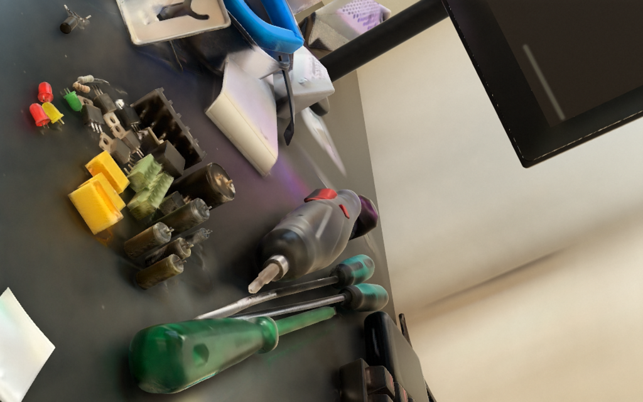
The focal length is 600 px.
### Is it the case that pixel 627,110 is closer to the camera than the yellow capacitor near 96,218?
no

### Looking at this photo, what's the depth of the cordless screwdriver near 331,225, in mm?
396 millimetres

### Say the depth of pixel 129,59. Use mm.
345 millimetres

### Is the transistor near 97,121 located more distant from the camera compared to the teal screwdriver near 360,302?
no

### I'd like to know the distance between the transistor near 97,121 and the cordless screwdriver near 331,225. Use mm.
171 millimetres

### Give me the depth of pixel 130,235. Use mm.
269 millimetres

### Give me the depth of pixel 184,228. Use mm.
280 millimetres

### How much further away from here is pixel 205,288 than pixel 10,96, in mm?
66 millimetres

